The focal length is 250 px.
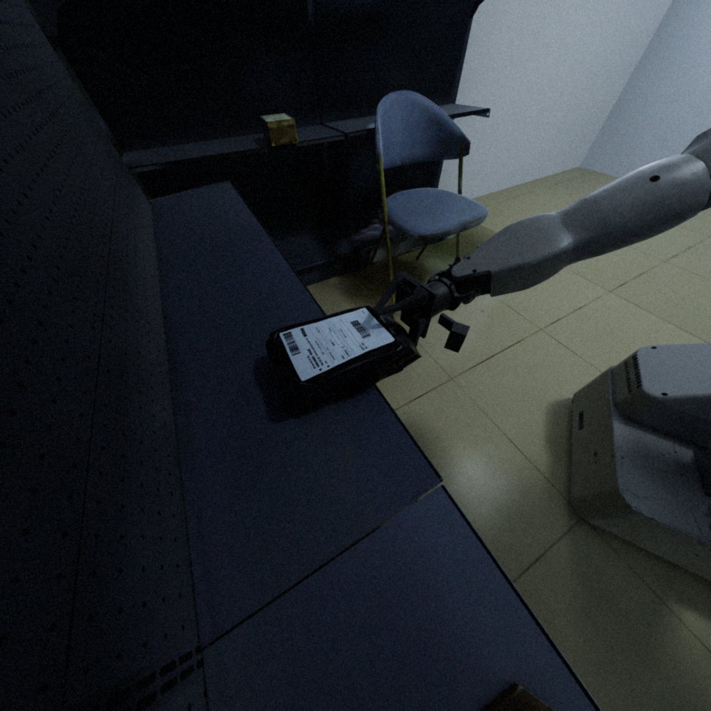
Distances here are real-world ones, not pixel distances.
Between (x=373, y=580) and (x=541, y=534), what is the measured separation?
0.84 metres

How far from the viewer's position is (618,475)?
661mm

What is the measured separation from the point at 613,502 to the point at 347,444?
0.80 metres

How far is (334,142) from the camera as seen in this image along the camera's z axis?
1.39 meters

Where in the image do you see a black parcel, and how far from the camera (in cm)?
(357, 337), 38.4 cm

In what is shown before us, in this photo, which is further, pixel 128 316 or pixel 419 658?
pixel 128 316

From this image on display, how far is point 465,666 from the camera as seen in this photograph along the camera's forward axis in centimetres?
21.8

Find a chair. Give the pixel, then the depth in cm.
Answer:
(435, 139), 117.6 cm

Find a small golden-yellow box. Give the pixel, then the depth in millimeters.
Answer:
[286,126], 1006 millimeters

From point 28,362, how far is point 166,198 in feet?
3.22

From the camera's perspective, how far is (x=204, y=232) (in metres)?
0.72

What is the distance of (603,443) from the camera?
0.76m

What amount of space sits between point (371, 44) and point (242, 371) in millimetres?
1708

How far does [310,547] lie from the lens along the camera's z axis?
275 millimetres

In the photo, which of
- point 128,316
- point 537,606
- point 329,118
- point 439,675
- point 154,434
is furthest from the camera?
point 329,118

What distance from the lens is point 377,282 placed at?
1.58m

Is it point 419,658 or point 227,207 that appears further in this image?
point 227,207

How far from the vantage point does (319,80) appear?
3.891 ft

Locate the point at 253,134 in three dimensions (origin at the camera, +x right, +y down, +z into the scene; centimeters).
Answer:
(-49.7, -107.3, 121.3)

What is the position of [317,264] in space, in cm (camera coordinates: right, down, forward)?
(-22.1, -53.3, 146.0)
